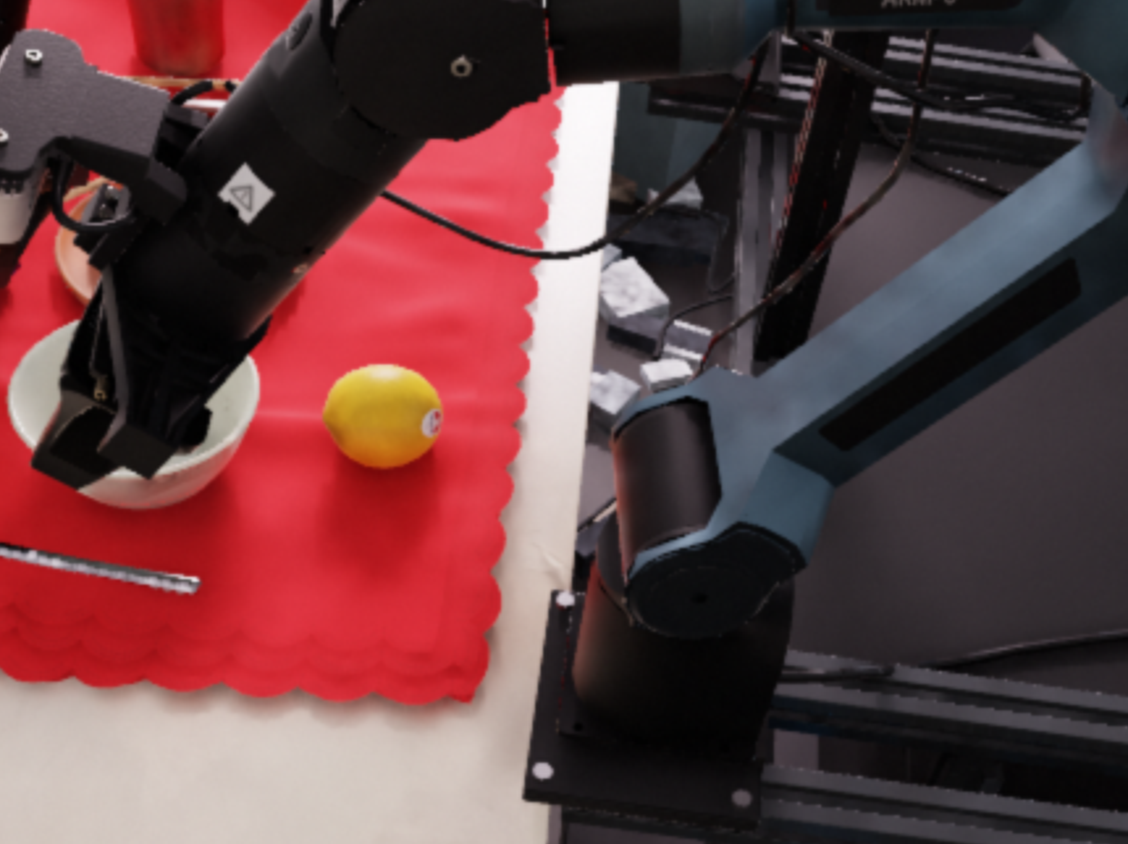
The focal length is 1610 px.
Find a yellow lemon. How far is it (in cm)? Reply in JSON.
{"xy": [405, 418], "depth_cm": 86.4}
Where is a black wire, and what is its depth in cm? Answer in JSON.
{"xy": [1082, 643], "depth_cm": 88.0}
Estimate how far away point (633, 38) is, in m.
0.48
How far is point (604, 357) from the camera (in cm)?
208.9
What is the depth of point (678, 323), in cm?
210.9
